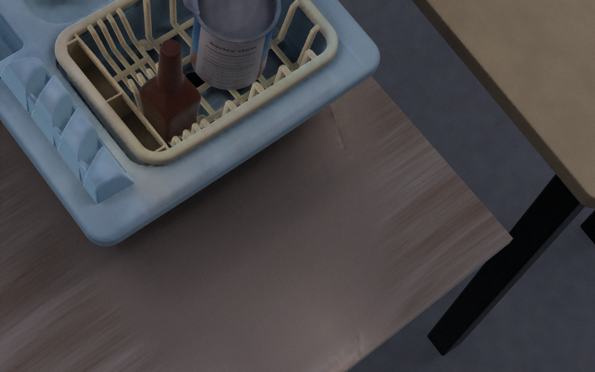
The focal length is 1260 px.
How far from the camera would you say the point at (488, 276) is?
=> 1438 mm.
Seen from the camera, which is farther off, the point at (261, 57) or the point at (465, 36)?
=> The point at (465, 36).
How far is the yellow dish rack near (124, 121) from where the picture was taken?
=> 961 mm.
How do the point at (210, 41) and the point at (555, 52) compare, which is closer to the camera?
=> The point at (210, 41).
